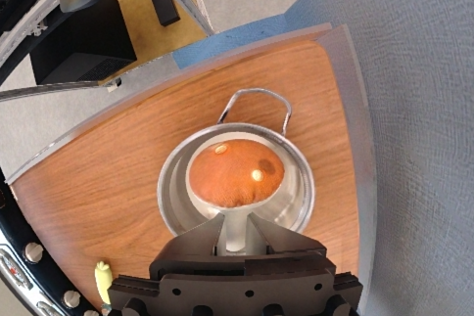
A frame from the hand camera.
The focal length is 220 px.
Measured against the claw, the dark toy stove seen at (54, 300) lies left.
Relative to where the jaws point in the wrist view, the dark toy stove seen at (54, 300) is 17 cm down.
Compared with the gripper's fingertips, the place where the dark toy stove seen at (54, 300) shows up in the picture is lower.
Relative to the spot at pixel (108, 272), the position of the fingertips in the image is higher.
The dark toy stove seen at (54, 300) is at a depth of 20 cm.
